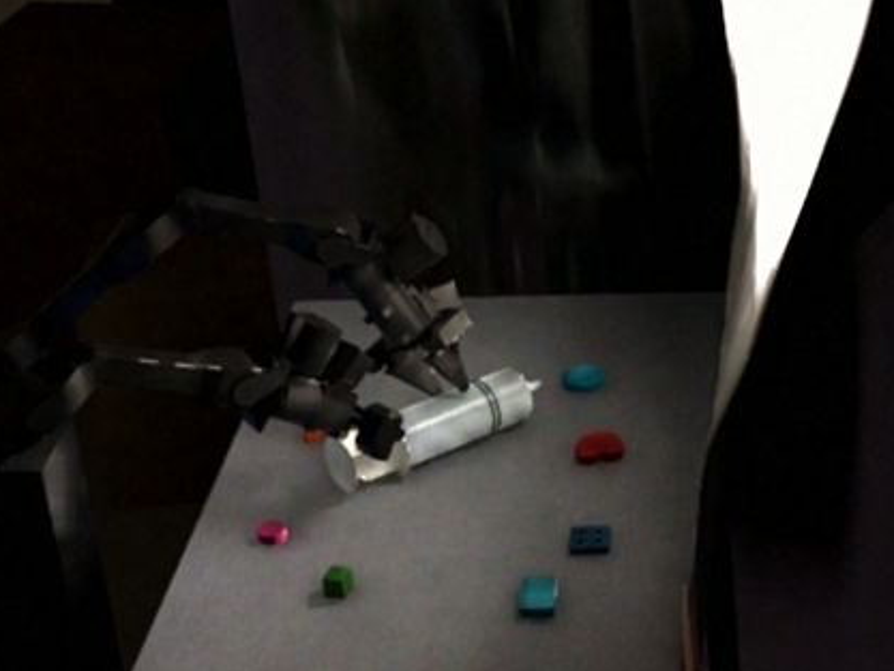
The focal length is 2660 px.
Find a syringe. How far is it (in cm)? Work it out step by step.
Location: (453, 412)
Opposite edges: (330, 470), (529, 392)
Size in pixels = sqrt((529 - 330)^2 + (470 - 392)^2) = 214 px
Real size ≈ 27.4 cm
Depth = focal length * real size / size in pixels = 2660 * 27.4 / 214 = 340.6 cm
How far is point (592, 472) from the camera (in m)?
3.243
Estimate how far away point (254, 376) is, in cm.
309.0
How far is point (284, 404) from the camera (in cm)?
312.8
